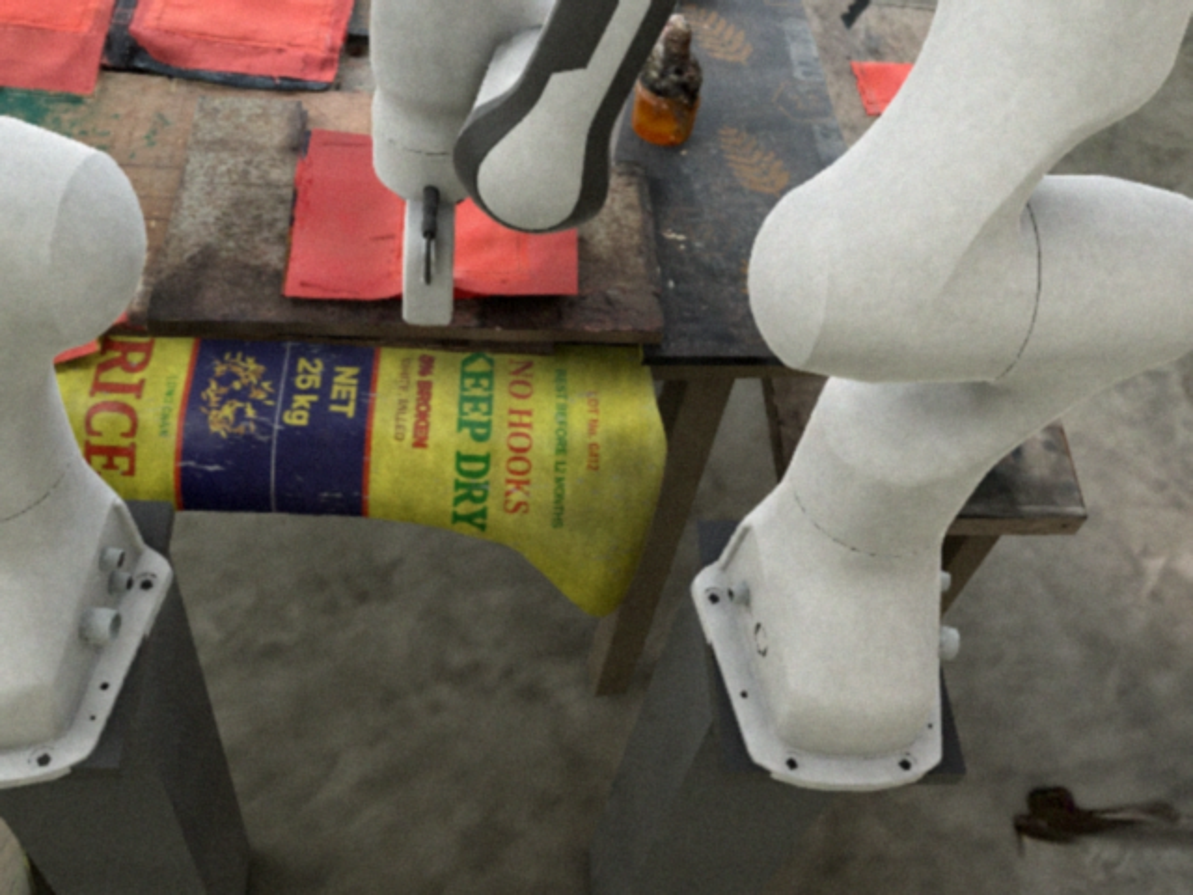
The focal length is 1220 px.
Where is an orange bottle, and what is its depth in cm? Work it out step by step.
Location: (664, 107)
Edges: (660, 145), (676, 37)
Apparent size = √((676 − 660)² + (145 − 37)²) = 109 px
Actual size ≈ 11.1 cm
Distance = focal length × actual size ÷ apparent size = 1220 × 11.1 ÷ 109 = 124.2 cm
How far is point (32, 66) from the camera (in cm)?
116.9
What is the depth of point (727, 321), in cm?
107.5
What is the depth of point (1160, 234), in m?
0.615
